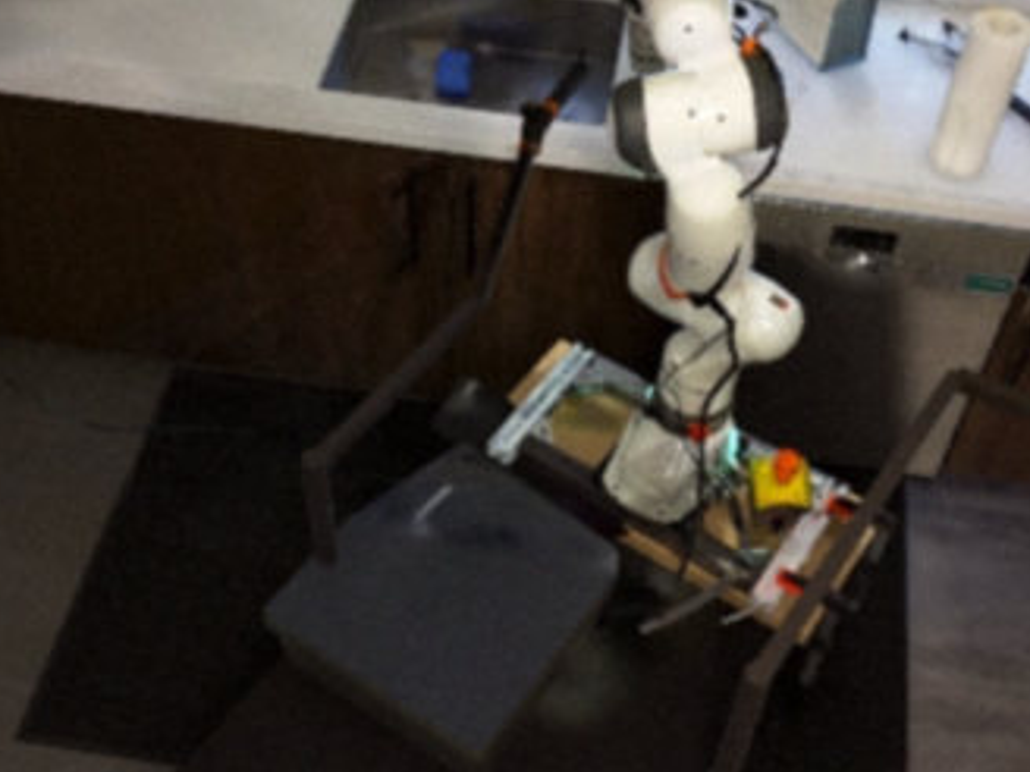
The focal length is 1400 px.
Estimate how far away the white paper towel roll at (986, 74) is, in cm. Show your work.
Real size: about 29.6 cm
Endpoints: (950, 175), (1009, 10)
Size in pixels = sqrt((1009 - 950)^2 + (175 - 10)^2) = 175 px
Distance = focal length * real size / size in pixels = 1400 * 29.6 / 175 = 236.8 cm
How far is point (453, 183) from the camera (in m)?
2.60
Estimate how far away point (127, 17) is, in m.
2.66
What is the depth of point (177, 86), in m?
2.54
